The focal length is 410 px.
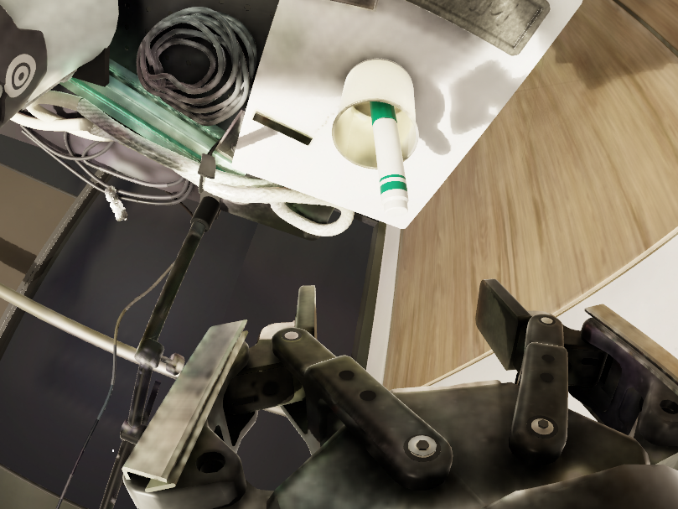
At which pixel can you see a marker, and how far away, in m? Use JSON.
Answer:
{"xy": [392, 154], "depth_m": 0.270}

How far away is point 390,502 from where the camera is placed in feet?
0.206

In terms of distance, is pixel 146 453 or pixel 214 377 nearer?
pixel 146 453

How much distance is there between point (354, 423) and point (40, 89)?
36.7 cm

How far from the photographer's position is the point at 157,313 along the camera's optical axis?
0.455 metres

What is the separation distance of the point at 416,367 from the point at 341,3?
2.491 ft

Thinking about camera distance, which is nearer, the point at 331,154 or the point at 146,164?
the point at 331,154

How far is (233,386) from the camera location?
10.8 cm

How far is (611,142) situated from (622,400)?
55.9 cm

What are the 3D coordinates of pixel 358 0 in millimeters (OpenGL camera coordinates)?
(15, 181, -251)

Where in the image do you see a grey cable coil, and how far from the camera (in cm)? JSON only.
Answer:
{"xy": [159, 81], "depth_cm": 36.5}

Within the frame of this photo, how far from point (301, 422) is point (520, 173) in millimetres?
749

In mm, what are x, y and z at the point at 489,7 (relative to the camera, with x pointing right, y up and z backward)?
(101, 162, -221)

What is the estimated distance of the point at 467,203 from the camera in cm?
92.0

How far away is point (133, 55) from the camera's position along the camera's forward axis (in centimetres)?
35.7

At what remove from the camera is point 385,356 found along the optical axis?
1.042 meters

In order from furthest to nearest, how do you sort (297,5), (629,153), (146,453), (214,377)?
(629,153) → (297,5) → (214,377) → (146,453)

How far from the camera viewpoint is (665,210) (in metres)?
0.374

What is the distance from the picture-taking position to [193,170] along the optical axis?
15.58 inches
